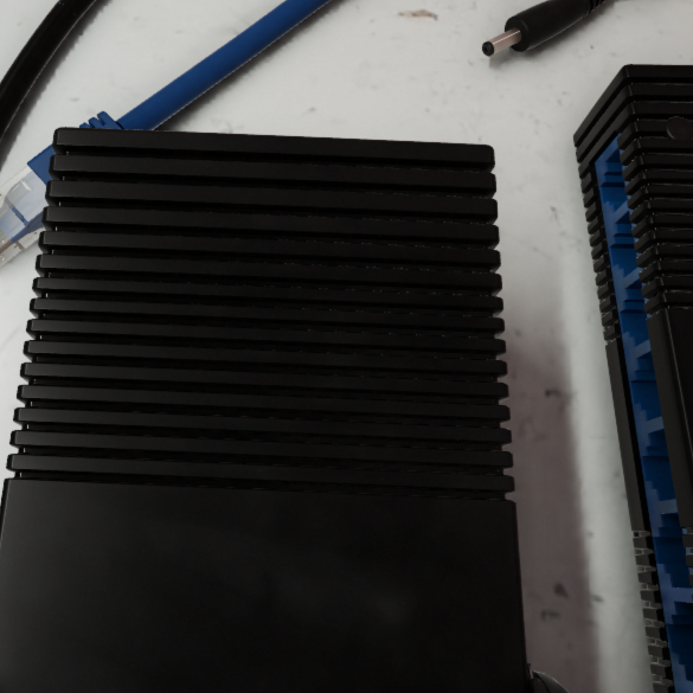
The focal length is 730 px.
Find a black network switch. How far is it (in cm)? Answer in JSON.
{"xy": [235, 539], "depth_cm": 9.1}
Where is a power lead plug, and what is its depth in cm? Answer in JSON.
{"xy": [582, 4], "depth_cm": 17.5}
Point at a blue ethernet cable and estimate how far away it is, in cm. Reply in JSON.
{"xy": [169, 100], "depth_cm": 16.7}
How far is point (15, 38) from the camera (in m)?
0.182
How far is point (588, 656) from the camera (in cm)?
13.3
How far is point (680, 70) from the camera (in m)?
0.144
